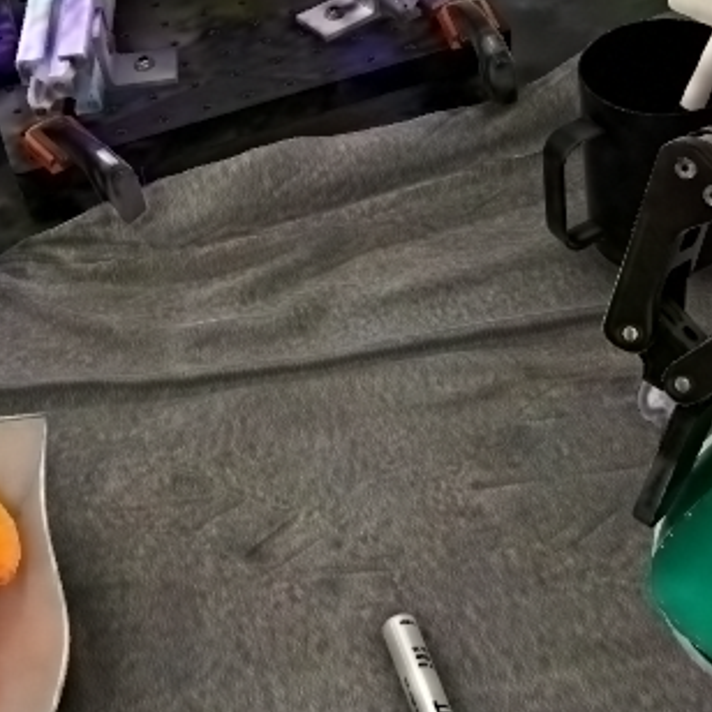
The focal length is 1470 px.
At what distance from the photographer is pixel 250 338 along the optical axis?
74.3 cm

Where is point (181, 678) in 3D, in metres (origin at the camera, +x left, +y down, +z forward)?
(0.069, 0.130, 0.605)

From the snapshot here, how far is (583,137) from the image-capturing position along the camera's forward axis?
2.222ft

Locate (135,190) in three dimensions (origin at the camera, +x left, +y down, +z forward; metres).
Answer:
(0.116, -0.088, 0.799)

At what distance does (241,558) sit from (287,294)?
6.73 inches

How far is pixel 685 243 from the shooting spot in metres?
0.39

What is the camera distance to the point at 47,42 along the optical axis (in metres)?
0.87

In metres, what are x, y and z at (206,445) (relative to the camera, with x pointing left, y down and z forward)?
(0.068, 0.041, 0.698)

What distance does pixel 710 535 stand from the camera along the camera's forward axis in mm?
380

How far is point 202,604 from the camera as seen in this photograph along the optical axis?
63.3 centimetres

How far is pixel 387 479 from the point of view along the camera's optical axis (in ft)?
2.19

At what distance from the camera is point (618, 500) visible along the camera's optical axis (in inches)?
25.10

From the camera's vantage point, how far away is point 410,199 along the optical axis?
2.632 ft
